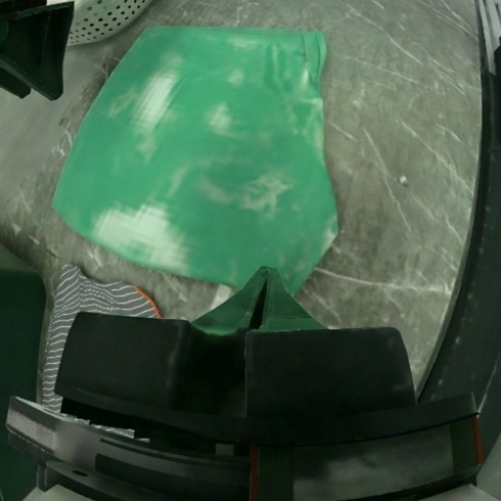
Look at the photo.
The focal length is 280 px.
Give the along-axis distance from the fingertip plane to the white plastic basket at pixel x=89, y=15. In cm, please. Just the number.
22.1
Figure out the distance from the fingertips to pixel x=342, y=7. In cm, please. Just the number.
31.6
How far past the fingertips, in the pointing direction, is pixel x=224, y=103 in cm? Just the number.
14.2
How far laterally do the gripper fingers have to travel to be aligned with the white plastic basket at pixel x=89, y=15 in cm? Just the number. Count left as positive.
20.3
Which side would I find pixel x=224, y=103 on relative to my fingers, left or right?
left
